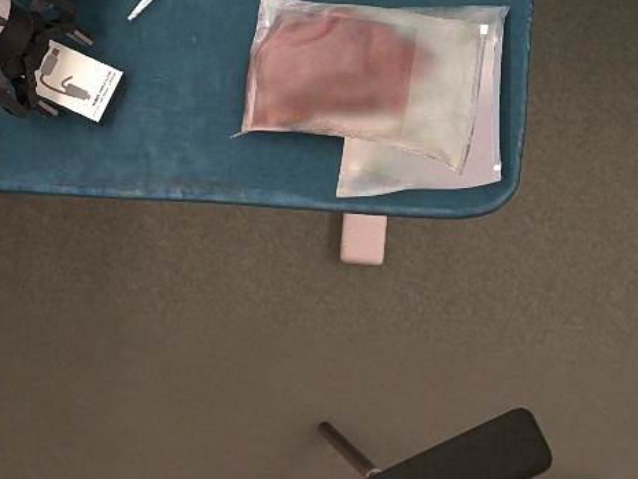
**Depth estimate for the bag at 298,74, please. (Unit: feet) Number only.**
6.5

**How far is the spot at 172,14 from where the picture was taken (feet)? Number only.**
6.7

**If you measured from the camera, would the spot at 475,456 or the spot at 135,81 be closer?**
spot at 475,456

